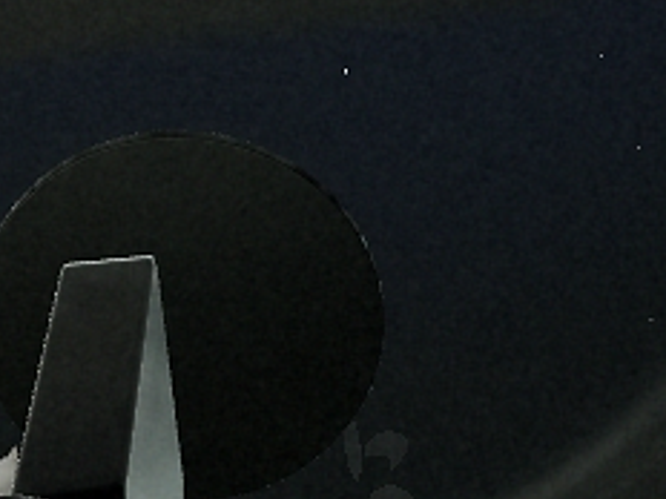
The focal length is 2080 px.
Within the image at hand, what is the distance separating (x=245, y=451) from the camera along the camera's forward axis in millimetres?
301

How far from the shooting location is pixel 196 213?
0.286m

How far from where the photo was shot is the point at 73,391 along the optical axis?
0.136 metres

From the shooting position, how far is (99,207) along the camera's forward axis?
0.936 feet
